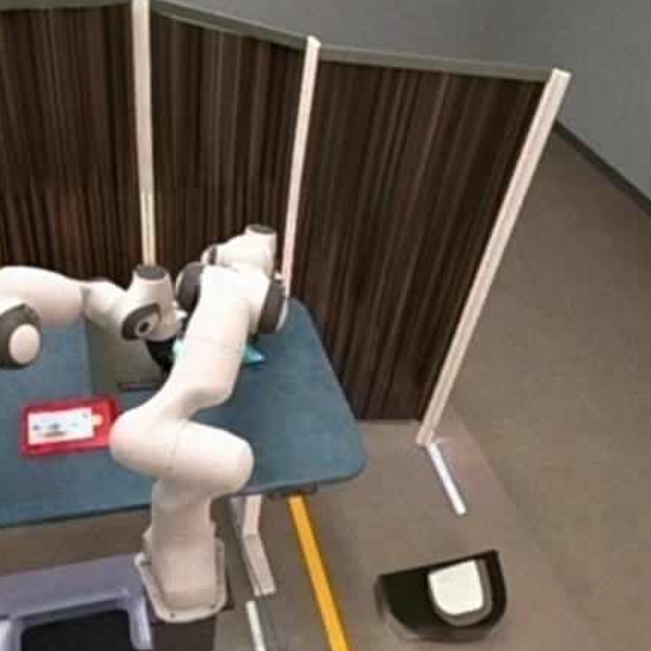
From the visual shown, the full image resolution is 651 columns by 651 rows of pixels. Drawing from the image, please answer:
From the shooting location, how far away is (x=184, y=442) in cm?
118.9

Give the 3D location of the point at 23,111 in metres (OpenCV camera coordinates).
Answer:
(-0.792, -0.556, 1.919)

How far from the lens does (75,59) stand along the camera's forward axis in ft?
6.272

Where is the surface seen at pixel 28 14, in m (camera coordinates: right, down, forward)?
(-0.717, -0.743, 1.790)

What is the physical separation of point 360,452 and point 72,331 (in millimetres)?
862

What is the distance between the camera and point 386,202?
83.26 inches

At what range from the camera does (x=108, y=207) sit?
2214 millimetres

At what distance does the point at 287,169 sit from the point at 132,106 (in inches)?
18.87

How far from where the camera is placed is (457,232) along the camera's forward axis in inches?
87.36

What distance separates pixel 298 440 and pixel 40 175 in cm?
106.8

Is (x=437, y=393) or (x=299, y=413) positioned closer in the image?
(x=299, y=413)

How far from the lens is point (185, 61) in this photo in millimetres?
1930

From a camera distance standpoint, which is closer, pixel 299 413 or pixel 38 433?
pixel 38 433

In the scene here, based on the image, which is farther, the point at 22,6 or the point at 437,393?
the point at 437,393

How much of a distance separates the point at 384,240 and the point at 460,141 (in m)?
0.355

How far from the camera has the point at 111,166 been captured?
2131mm

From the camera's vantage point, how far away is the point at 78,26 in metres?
1.870
